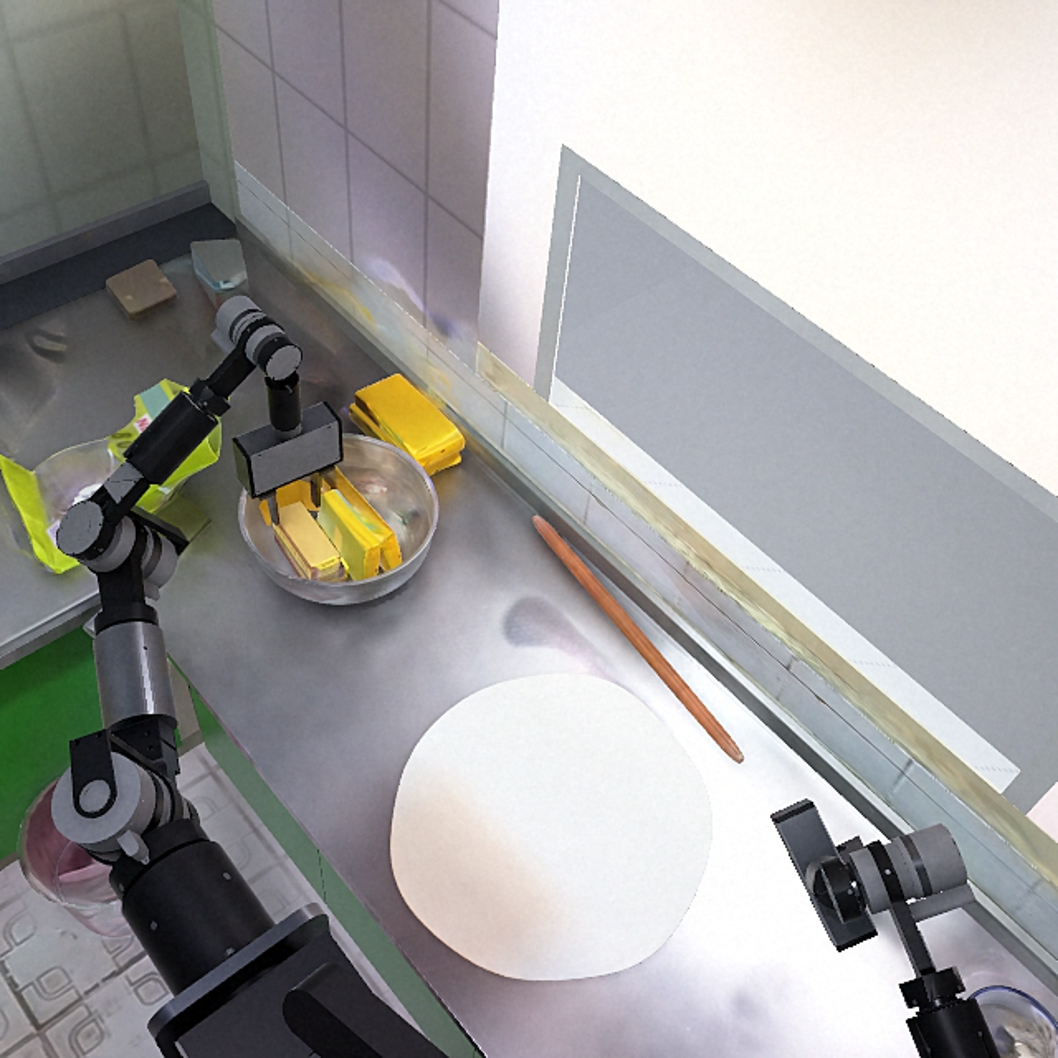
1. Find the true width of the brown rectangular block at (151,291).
About 0.10m
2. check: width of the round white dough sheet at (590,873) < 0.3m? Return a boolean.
False
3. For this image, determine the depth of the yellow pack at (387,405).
About 1.92m
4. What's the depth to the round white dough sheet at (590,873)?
About 1.52m
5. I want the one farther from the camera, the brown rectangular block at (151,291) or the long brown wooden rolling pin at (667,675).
The brown rectangular block
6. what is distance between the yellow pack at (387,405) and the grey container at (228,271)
About 0.44m
